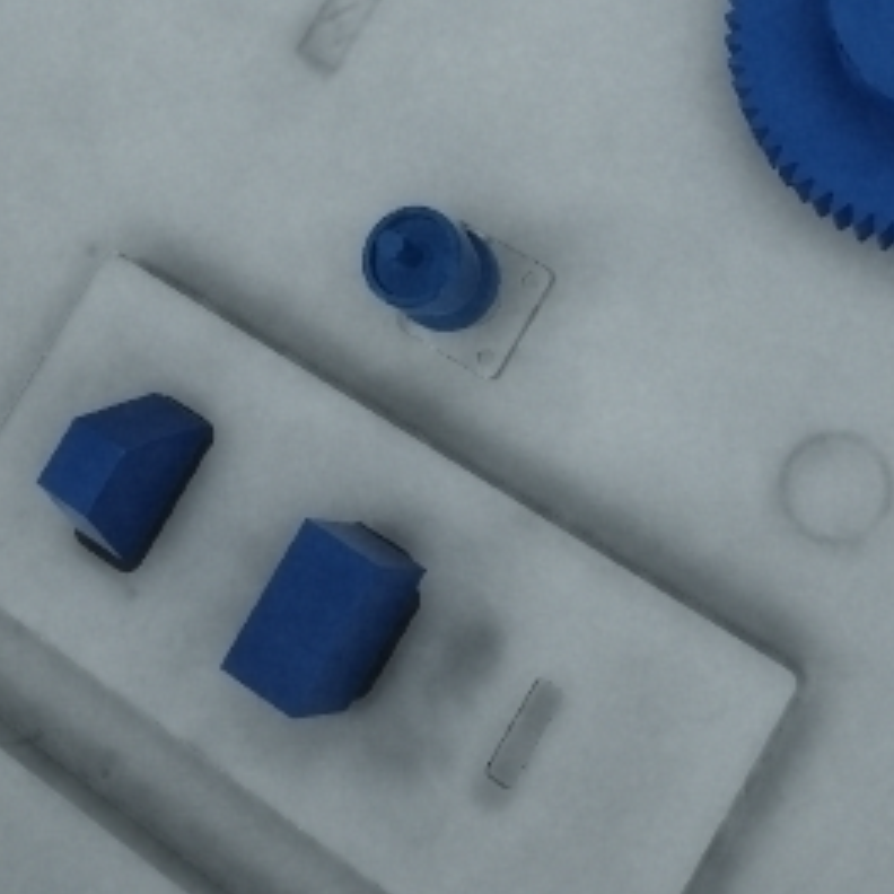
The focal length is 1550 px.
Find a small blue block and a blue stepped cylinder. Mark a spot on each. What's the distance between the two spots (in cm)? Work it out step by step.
Small blue block: at (137, 438), depth ≈ 20.3 cm
Blue stepped cylinder: at (411, 265), depth ≈ 19.3 cm
Gap in the image plane ≈ 4.4 cm
Depth gap = 20.3 - 19.3 = 1.0 cm
Straight-line distance = √(gap in the image plane² + depth gap²) = √(4.4² + 1.0²) = 4.5 cm
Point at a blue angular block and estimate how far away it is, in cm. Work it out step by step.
Pixel: (326, 587)
Edge pixels: (274, 704), (372, 534)
Span in the image = √((372 - 274)² + (704 - 534)²) = 196 px
Physical span ≈ 2.4 cm
Distance from the camera = focal length · physical span / span in the image = 1550 · 2.4 / 196 = 19.0 cm
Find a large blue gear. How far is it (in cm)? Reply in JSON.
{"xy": [855, 106], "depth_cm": 20.3}
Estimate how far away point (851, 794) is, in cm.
19.4
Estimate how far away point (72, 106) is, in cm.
24.2
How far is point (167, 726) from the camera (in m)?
0.21
